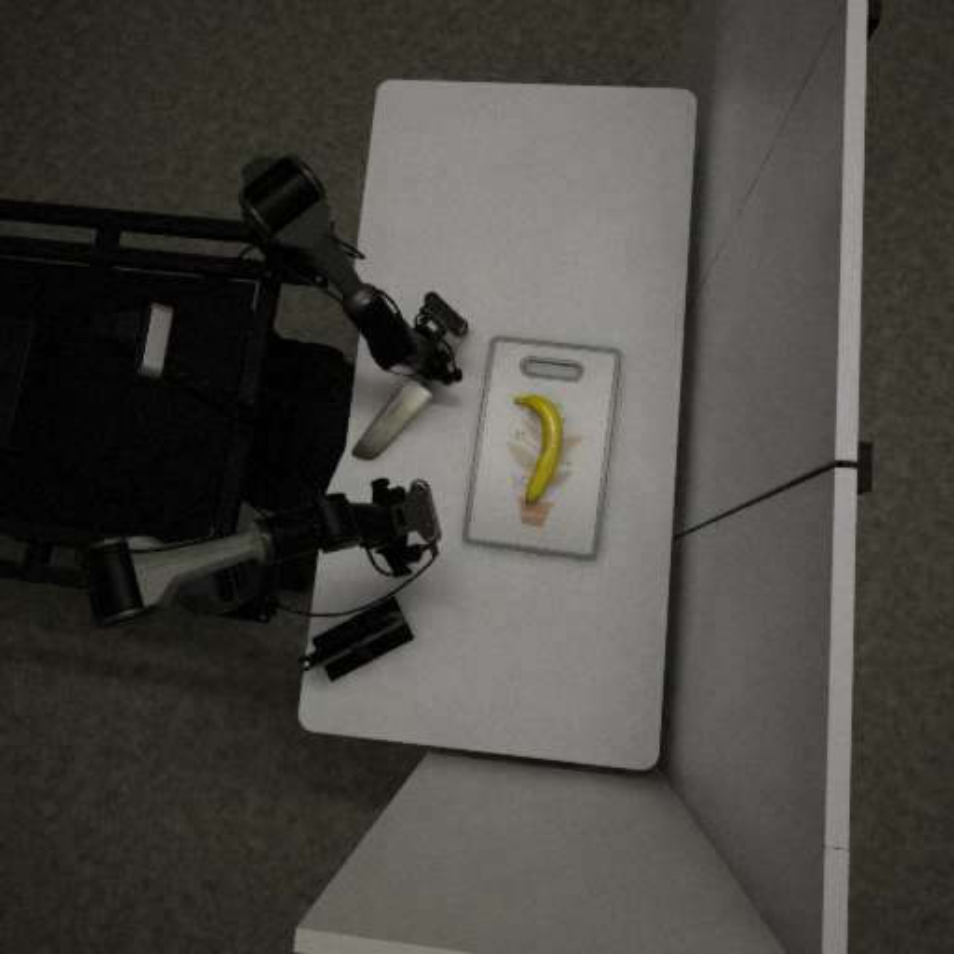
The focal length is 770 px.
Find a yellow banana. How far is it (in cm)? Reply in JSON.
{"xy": [539, 403], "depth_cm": 128.9}
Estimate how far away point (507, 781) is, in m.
1.165
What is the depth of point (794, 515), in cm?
72.8
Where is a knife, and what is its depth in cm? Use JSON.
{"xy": [397, 410], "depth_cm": 134.8}
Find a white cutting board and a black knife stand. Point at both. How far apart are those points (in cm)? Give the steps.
White cutting board: at (552, 520), depth ~ 129.5 cm
Black knife stand: at (358, 638), depth ~ 122.9 cm
Gap in the image plane ~ 36.5 cm
Depth gap = 129.5 - 122.9 = 6.6 cm
Total distance = sqrt(gap in the image plane**2 + depth gap**2) = sqrt(36.5**2 + 6.6**2) = 37.1 cm
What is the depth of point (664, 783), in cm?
125.5
